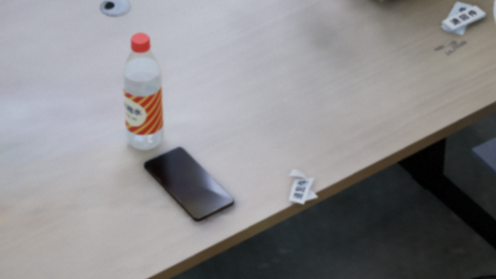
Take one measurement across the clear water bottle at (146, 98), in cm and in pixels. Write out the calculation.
True span ≈ 6.2 cm
Edges: (124, 100), (162, 98)
Apparent span = √((162 - 124)² + (100 - 98)²) = 38 px
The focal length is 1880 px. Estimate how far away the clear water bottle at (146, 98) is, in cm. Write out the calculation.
Depth = focal length · true span / apparent span = 1880 · 6.2 / 38 = 306.7 cm
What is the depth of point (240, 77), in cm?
329.4
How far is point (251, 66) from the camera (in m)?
3.318
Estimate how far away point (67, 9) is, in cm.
342.2
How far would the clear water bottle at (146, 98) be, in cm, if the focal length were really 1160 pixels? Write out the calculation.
Depth = focal length · true span / apparent span = 1160 · 6.2 / 38 = 189.3 cm
